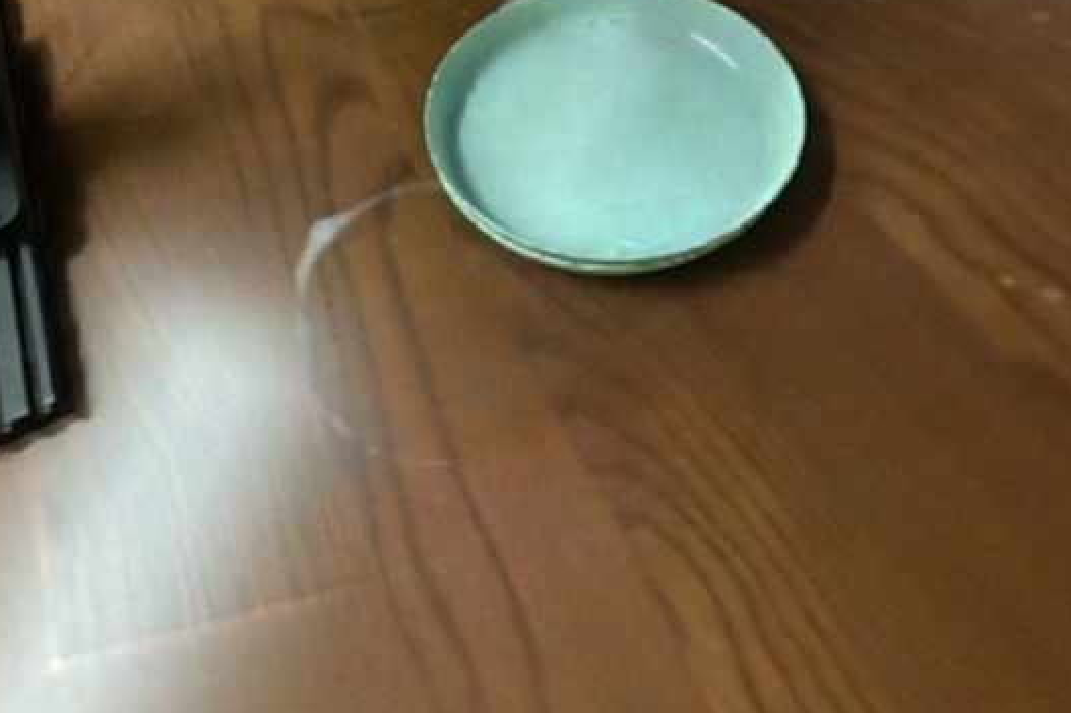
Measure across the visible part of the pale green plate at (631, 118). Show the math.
True size ≈ 18.6 cm
Opposite edges: (425, 123), (804, 123)
Apparent size = 804 - 425 = 379 px
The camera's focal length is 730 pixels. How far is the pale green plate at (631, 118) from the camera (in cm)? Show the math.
Distance from the camera = focal length * true size / apparent size = 730 * 18.6 / 379 = 35.8 cm
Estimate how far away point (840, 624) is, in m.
0.269
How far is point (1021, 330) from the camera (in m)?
0.309
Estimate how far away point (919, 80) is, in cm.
37.9
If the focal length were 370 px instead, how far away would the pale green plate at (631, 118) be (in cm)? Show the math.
Distance from the camera = focal length * true size / apparent size = 370 * 18.6 / 379 = 18.2 cm
